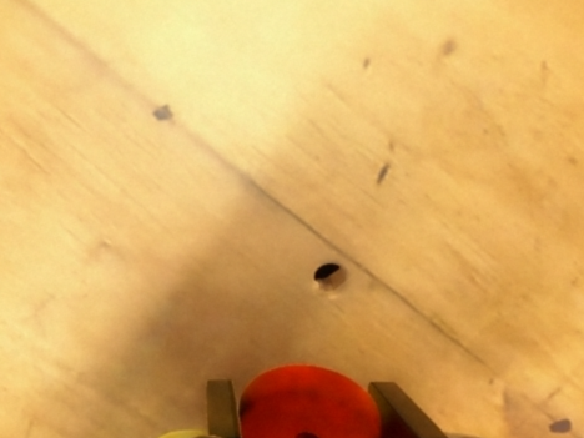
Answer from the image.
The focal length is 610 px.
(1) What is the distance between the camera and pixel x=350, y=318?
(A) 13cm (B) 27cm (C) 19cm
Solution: C
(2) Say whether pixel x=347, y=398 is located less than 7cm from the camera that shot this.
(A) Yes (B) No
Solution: B
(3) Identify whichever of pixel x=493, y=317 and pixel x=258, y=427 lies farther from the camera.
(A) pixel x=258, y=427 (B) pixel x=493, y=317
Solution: B
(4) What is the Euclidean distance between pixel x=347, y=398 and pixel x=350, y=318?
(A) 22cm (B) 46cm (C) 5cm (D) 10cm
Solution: C
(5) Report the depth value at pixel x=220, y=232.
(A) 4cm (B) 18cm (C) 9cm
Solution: B
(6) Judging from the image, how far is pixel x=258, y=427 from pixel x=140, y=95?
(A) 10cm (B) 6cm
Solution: A
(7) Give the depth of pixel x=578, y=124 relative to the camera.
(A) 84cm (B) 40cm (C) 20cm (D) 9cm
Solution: C
